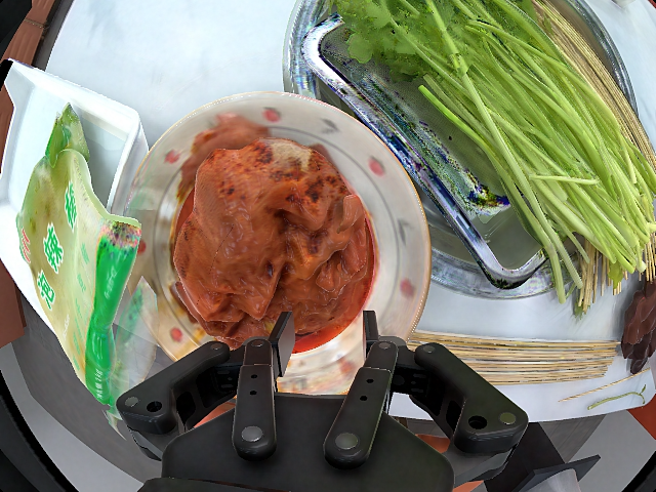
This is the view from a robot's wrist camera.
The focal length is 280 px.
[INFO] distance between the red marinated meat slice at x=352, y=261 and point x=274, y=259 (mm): 52
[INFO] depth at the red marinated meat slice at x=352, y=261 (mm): 189
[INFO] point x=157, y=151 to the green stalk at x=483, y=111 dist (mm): 226
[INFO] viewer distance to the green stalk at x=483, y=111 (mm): 147
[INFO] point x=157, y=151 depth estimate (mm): 171
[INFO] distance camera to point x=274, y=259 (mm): 177
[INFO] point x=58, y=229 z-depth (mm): 174
